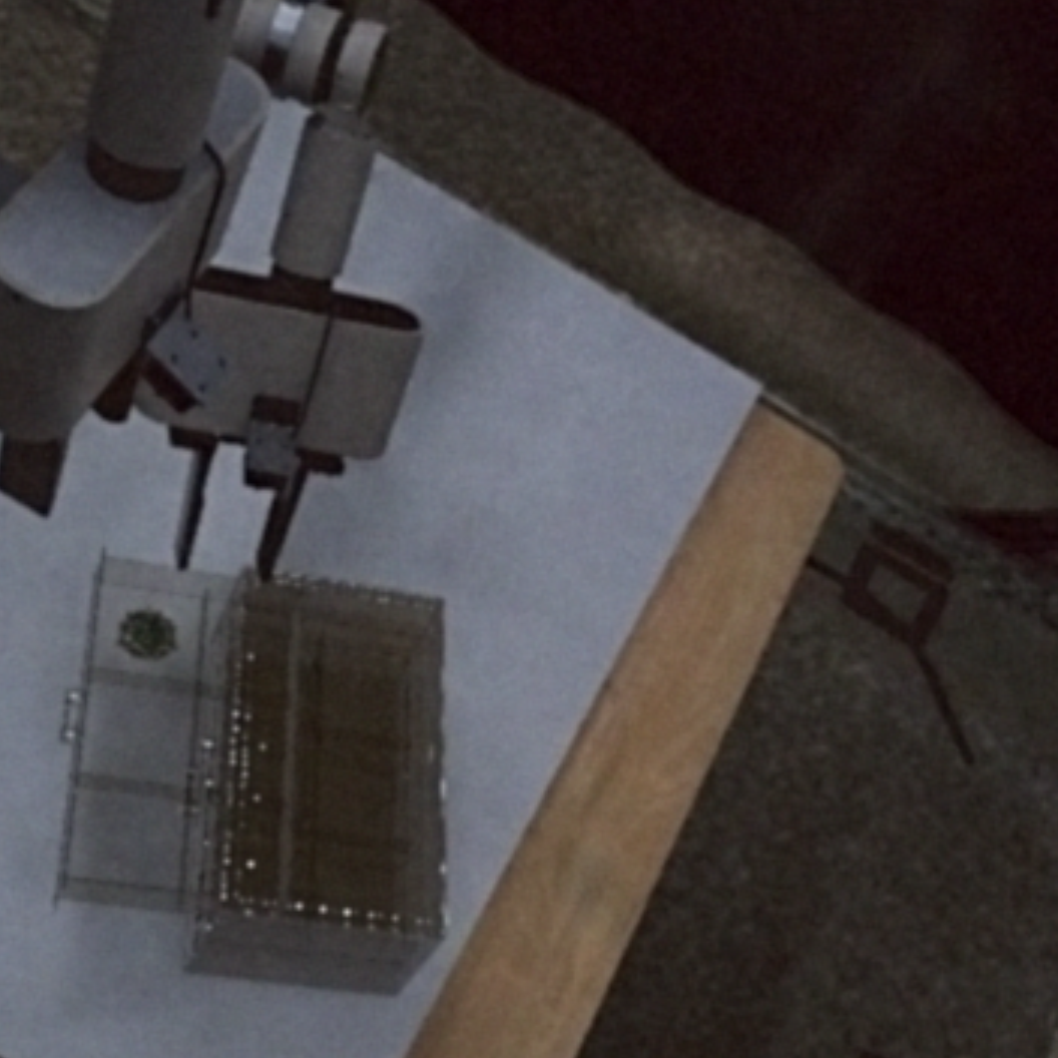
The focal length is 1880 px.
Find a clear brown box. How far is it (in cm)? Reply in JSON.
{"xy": [314, 716], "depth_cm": 113.0}
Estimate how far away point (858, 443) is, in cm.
233.5
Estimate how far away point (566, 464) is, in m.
1.439
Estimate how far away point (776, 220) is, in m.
2.560
